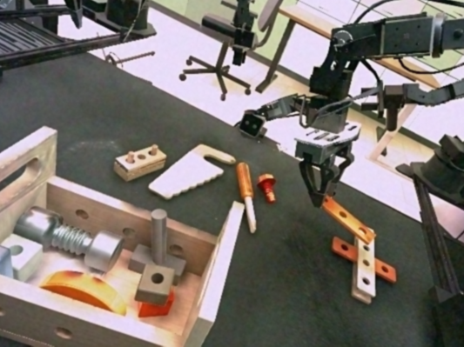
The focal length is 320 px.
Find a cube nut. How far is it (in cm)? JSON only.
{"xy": [158, 282], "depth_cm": 30.7}
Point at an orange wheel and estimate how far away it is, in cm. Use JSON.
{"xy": [103, 298], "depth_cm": 24.6}
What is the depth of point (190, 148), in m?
0.582
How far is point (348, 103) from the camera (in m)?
0.434
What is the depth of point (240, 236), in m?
0.463
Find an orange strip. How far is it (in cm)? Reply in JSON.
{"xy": [351, 222], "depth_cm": 47.3}
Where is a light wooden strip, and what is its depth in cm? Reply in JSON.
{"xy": [367, 272], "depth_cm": 47.8}
